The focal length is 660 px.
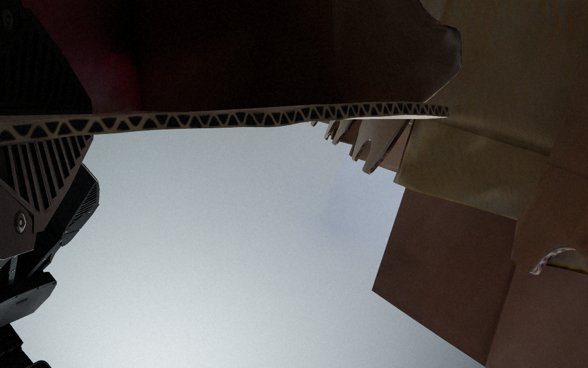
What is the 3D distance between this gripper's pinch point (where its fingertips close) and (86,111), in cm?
1.4

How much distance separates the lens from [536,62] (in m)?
0.471

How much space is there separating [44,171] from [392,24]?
163 mm

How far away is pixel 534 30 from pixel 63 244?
460mm

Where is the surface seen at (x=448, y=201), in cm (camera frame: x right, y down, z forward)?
(20.6, 2.3, 88.7)

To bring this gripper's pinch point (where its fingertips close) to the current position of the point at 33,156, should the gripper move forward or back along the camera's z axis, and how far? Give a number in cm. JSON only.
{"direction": "back", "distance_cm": 3.5}

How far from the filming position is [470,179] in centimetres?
48.3

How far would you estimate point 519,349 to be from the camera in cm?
75.4

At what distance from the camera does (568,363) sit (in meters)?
0.665

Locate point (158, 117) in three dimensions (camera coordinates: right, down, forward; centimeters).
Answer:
(-3.0, -1.5, 14.8)

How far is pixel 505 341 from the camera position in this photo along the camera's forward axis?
78.7cm

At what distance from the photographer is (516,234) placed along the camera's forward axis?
34.8cm

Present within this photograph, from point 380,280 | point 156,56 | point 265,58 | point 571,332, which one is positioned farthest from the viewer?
point 380,280

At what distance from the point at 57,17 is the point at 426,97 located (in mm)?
189

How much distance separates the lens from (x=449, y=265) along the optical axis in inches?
34.51

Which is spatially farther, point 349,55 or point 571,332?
point 571,332

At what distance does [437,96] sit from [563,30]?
0.332 ft

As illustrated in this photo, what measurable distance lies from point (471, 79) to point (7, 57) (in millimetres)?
370

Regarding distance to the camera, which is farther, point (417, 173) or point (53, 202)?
point (417, 173)

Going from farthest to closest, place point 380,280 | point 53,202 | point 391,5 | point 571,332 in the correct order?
1. point 380,280
2. point 571,332
3. point 391,5
4. point 53,202

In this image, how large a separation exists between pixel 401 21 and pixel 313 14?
41 mm

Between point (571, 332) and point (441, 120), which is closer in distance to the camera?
point (441, 120)

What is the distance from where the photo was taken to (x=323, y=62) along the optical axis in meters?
0.294

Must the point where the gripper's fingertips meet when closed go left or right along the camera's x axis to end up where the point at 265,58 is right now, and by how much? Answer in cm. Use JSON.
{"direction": "right", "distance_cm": 6.1}

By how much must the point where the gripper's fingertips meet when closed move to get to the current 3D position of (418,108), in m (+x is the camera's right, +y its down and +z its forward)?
(0.120, -0.008, 0.036)

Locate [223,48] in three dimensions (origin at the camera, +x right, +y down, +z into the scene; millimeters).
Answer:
(-35, -68, 331)

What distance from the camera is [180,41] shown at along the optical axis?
350 millimetres
